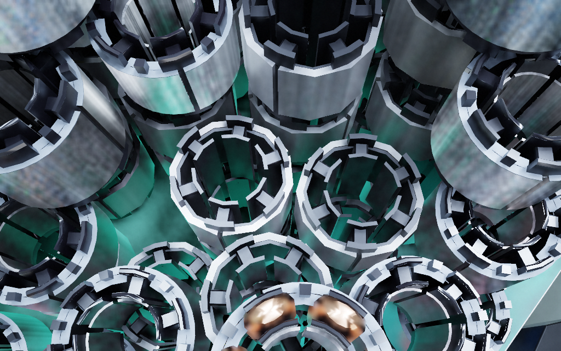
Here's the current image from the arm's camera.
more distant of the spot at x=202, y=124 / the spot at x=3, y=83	The spot at x=202, y=124.
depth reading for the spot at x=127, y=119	199 millimetres.
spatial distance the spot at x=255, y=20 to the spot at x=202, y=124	42 millimetres.
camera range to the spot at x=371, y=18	125 millimetres.
